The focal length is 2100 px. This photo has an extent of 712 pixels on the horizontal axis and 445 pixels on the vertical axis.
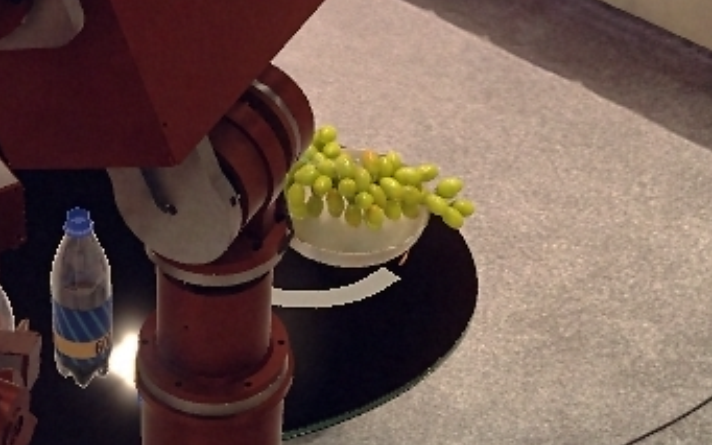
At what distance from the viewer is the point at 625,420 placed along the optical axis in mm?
2842

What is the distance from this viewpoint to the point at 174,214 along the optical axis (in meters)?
1.687

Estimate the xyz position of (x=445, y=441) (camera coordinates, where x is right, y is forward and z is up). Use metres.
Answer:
(0.119, 2.794, -0.292)

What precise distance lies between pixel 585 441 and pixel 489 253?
0.386 metres

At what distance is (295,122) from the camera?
1739 mm

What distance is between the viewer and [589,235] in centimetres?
312.9

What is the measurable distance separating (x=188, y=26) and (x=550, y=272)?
5.138ft

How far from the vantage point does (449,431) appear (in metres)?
2.809

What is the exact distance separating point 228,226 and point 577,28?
6.393 ft

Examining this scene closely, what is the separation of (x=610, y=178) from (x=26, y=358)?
1.420 meters

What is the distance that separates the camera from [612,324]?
2984 millimetres

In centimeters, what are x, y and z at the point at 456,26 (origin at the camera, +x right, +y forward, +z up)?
(16.7, 351.3, 32.8)

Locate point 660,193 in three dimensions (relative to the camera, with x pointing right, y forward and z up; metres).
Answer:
(0.465, 3.212, 0.045)

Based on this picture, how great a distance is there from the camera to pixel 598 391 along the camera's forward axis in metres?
2.881

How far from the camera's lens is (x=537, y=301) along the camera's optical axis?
3.011 m

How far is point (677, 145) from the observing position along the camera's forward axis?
3.304 meters

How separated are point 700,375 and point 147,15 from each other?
1.574m
